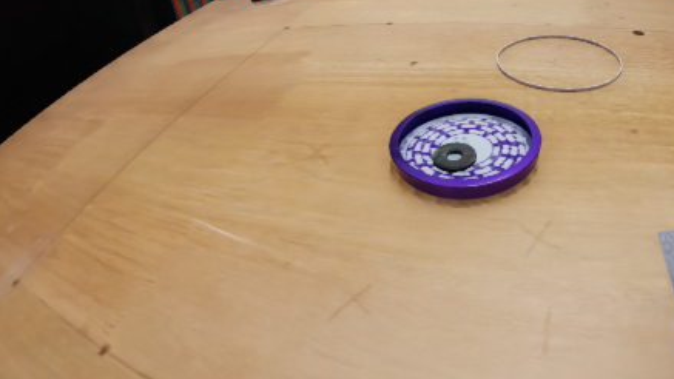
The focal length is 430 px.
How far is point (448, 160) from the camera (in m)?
0.179
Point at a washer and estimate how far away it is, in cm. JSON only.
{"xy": [466, 160], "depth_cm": 17.8}
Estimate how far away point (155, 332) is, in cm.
12.7
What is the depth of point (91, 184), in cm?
21.2
